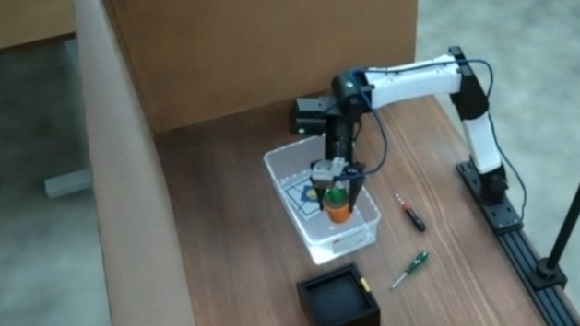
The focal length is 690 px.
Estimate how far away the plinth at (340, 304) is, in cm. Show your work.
Actual size ≈ 15.2 cm
Endpoints: (307, 319), (371, 292)
Size in pixels = √((371 − 307)² + (319 − 292)²) = 69 px
Distance from the camera = focal length × actual size / size in pixels = 690 × 15.2 / 69 = 152.0 cm
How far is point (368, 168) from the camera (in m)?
1.81
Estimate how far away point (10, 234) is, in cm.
260.9
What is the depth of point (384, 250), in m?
1.65
